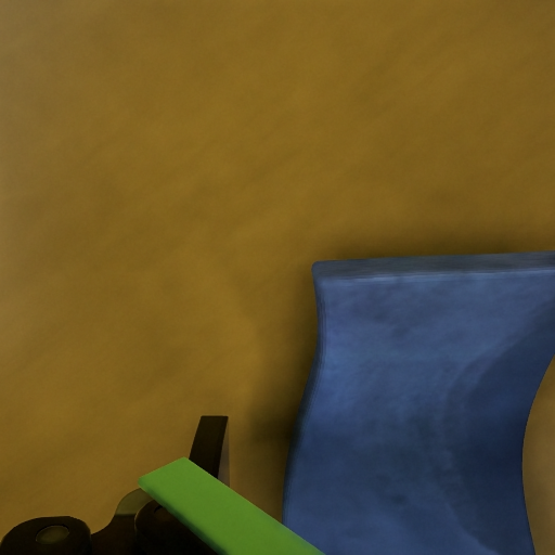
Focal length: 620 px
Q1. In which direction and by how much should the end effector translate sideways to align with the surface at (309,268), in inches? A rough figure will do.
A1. Left: 1 inch.

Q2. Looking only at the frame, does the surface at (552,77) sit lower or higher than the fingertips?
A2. In the frame, the surface at (552,77) appears higher than the fingertips.

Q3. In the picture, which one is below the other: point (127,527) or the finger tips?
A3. In the picture, point (127,527) is below the finger tips.

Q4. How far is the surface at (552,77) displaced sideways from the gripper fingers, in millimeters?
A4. Right: 37 millimeters.

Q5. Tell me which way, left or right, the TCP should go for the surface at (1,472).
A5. Left.

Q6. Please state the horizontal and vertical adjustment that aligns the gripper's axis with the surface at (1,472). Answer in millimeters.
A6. It's 109 millimeters left and 16 millimeters down in the gripper's frame.

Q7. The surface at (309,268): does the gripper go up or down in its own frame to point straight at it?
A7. For pointing at the surface at (309,268), the required vertical shift in the gripper's own frame is up.

